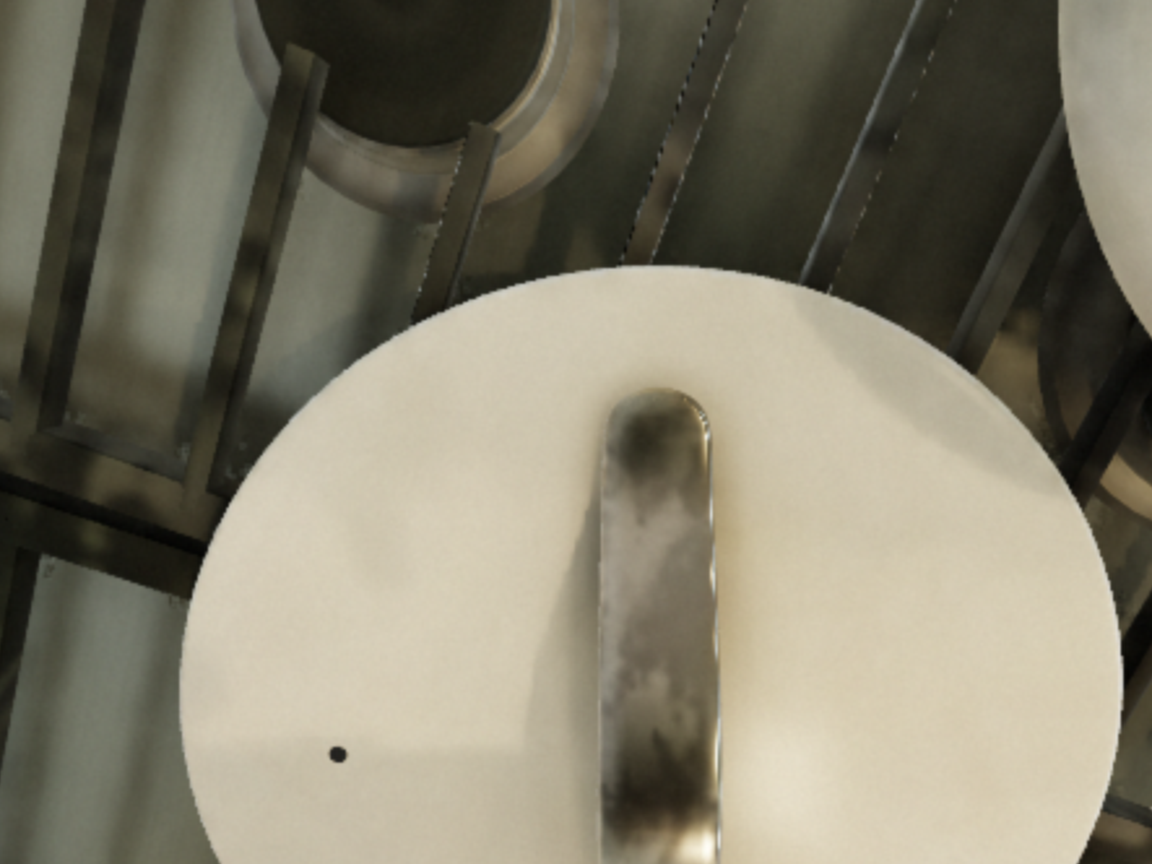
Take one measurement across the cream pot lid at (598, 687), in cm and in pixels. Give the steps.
Real size: about 19.9 cm
Edges: (180, 687), (1122, 687)
Size in pixels = 1122 - 180 = 942 px
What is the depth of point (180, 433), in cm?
20.5
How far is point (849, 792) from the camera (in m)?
0.172
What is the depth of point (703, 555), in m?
0.146
